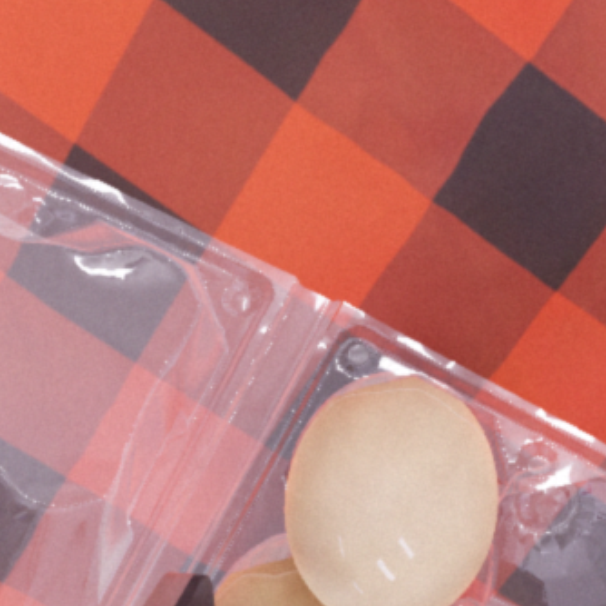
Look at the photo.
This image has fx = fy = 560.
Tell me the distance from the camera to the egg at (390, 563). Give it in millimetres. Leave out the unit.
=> 86
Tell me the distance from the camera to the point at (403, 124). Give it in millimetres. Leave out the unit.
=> 136
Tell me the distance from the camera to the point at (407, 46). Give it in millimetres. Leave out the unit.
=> 133
